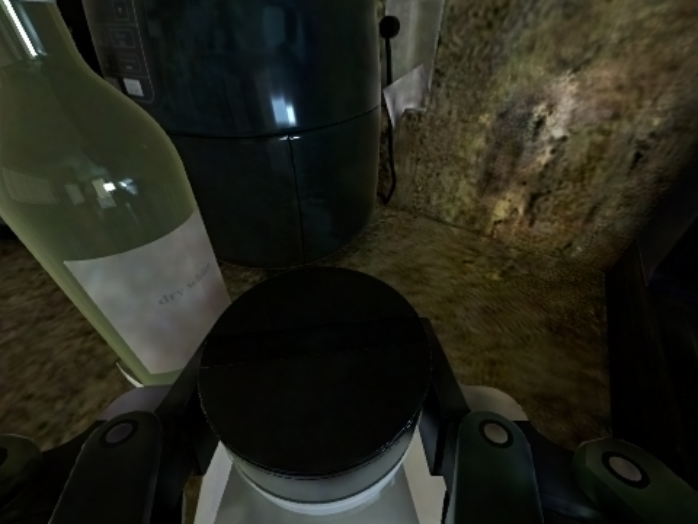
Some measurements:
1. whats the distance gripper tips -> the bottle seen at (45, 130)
About 4.8 inches straight-line.
